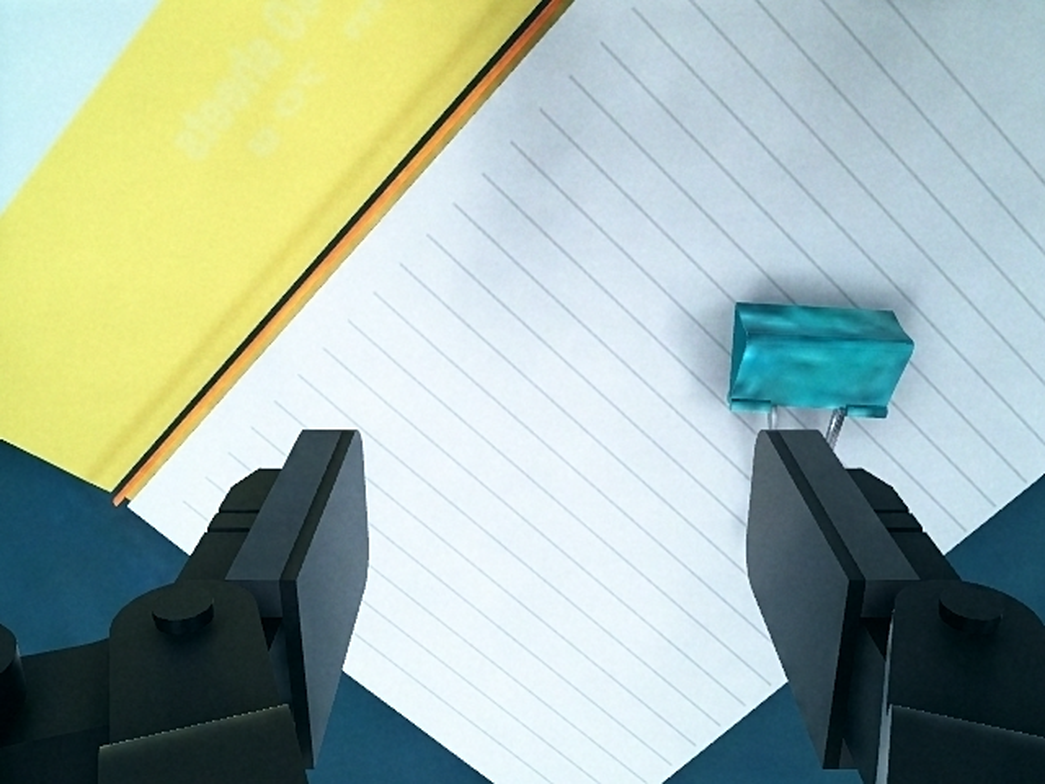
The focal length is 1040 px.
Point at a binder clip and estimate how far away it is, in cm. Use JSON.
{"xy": [802, 374], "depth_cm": 20.1}
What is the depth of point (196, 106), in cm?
18.6
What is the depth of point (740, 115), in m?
0.19
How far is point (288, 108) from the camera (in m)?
0.19
